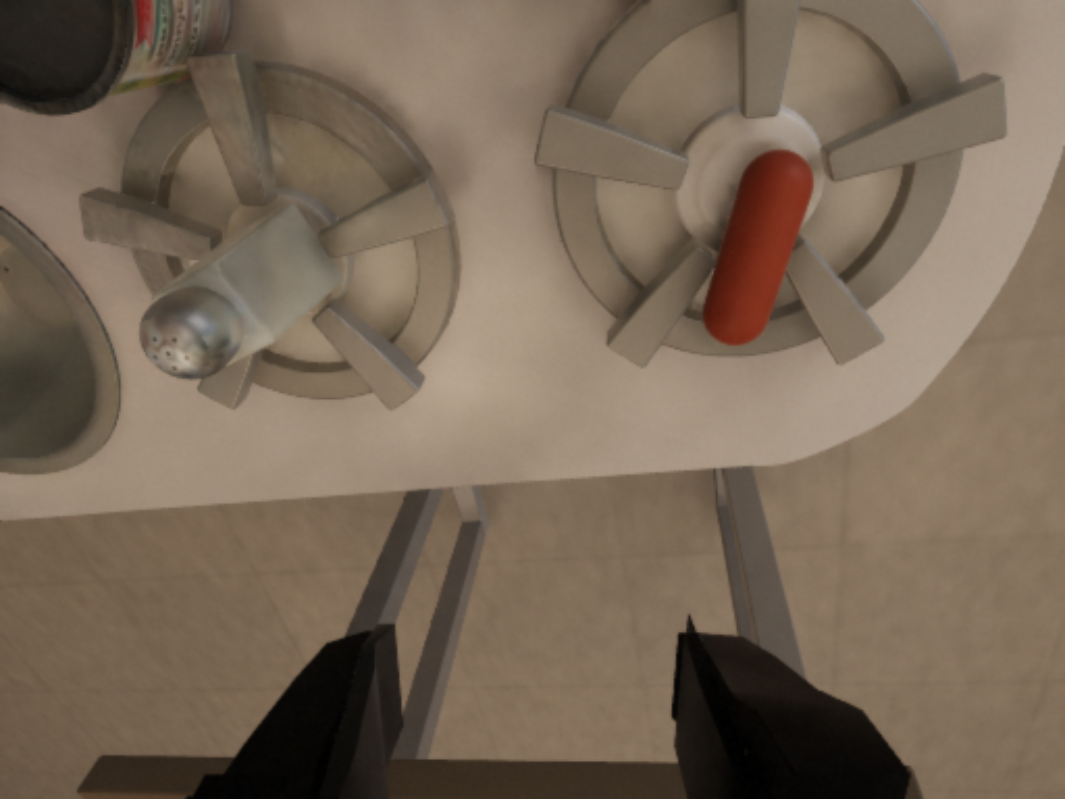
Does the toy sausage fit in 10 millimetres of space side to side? no
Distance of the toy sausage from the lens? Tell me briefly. Estimated at 201 millimetres.
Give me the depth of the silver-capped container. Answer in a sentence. It's roughly 229 millimetres from the lens.
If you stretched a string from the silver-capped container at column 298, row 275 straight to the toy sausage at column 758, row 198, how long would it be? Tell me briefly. Approximately 151 millimetres.
